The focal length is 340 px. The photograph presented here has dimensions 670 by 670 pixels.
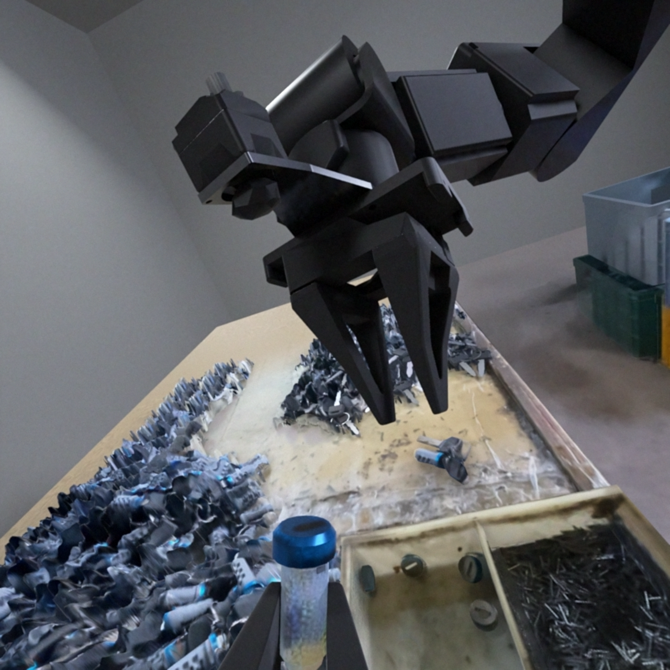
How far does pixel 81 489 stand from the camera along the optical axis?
1.362 feet

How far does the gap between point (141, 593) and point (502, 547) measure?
0.27 meters

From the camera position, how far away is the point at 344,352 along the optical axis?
6.54 inches

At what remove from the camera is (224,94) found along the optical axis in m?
0.10

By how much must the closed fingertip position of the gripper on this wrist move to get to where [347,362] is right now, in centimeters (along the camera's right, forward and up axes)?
(1.3, 8.3, 5.2)

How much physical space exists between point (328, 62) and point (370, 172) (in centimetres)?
6.5

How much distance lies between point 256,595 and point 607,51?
1.699 feet

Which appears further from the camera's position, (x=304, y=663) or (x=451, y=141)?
(x=451, y=141)

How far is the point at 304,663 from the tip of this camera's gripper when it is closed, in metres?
0.01

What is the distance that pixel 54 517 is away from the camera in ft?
1.23

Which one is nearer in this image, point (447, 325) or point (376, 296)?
point (447, 325)

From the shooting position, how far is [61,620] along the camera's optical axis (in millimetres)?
253

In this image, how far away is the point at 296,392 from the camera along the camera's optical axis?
529 mm

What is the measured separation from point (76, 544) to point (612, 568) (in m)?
0.44

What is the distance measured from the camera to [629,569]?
0.641ft

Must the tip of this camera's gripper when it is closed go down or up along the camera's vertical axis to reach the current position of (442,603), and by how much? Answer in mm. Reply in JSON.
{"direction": "down", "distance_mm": 108}

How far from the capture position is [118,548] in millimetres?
306

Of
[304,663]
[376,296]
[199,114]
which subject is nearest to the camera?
[304,663]

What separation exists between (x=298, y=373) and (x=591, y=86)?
19.66 inches

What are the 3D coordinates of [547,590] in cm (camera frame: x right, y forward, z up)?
(12.5, 20.0, -15.0)

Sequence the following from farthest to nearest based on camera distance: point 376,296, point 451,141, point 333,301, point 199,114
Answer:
1. point 451,141
2. point 376,296
3. point 333,301
4. point 199,114

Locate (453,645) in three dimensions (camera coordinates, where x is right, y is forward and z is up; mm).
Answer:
(69, 199, -181)

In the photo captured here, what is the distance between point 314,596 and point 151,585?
0.27 meters

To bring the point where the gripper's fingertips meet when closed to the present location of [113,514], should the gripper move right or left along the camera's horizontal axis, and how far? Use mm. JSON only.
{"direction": "left", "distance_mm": 206}

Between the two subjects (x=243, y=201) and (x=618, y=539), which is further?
(x=618, y=539)

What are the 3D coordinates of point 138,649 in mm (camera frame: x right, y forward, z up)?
(-114, 198, -183)

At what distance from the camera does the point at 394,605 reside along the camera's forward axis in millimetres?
228
